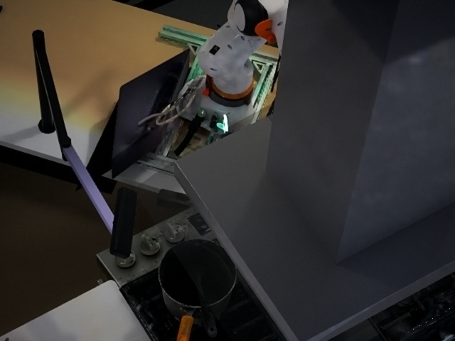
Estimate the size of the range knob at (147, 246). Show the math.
Actual size ≈ 5.4 cm
Edge pixels: (143, 254), (153, 237)
Size in the image = √((153 − 143)² + (254 − 237)²) = 20 px
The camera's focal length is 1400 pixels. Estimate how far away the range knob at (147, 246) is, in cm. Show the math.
Distance = focal length × actual size / size in the image = 1400 × 5.4 / 20 = 378.0 cm
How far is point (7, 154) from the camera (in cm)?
420.0
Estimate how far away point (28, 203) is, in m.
4.716
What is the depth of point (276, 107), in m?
2.685
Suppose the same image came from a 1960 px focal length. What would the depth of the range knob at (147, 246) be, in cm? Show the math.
Distance = focal length × actual size / size in the image = 1960 × 5.4 / 20 = 529.2 cm
